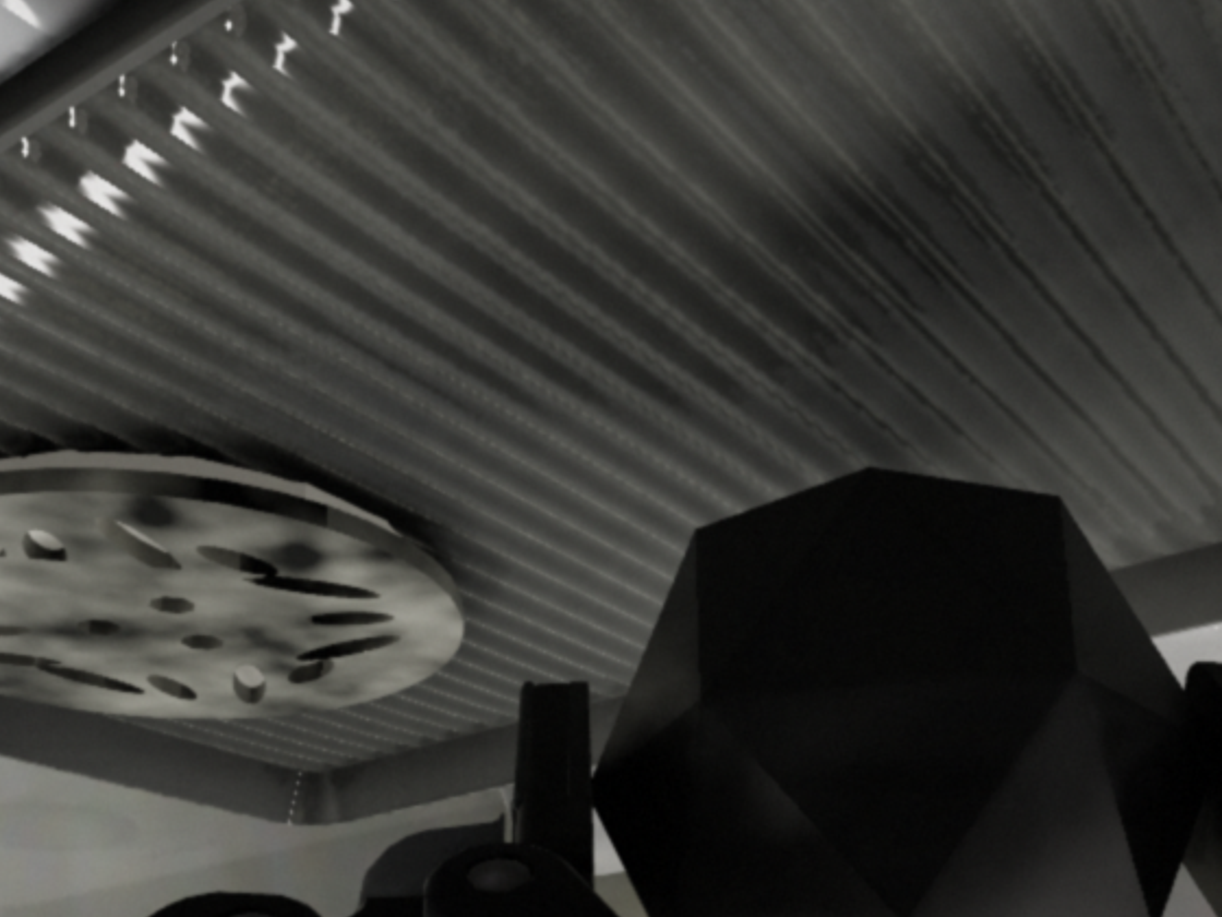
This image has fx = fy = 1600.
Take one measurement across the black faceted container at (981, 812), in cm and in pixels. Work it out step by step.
Physical size ~ 5.4 cm
Endpoints: (637, 669), (1171, 891)
Size in the image = sqrt((1171 - 637)**2 + (891 - 669)**2) = 578 px
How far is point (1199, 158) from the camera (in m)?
0.143
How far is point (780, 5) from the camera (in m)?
0.124
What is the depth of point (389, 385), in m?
0.174
